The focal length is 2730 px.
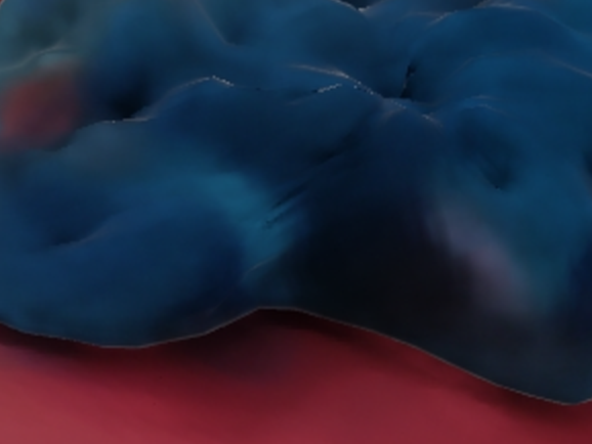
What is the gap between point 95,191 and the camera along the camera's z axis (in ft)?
1.008

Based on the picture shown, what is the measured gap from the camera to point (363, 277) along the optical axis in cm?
30.9

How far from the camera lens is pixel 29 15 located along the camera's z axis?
12.80 inches

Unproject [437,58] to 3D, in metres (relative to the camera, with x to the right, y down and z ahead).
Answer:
(0.017, -0.019, 0.322)

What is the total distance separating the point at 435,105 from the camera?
32.1cm

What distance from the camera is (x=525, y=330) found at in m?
0.307

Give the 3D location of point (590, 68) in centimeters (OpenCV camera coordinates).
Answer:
(3.5, -1.8, 32.2)

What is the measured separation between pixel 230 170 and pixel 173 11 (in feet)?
0.073

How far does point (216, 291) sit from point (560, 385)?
41mm

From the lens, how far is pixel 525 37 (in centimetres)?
32.1

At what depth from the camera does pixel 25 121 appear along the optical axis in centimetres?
31.2

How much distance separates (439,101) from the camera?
32.1cm

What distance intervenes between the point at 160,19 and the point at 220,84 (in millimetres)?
12

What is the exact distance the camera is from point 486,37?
32.1 centimetres

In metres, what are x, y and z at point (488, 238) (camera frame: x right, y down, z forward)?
(0.022, 0.002, 0.308)
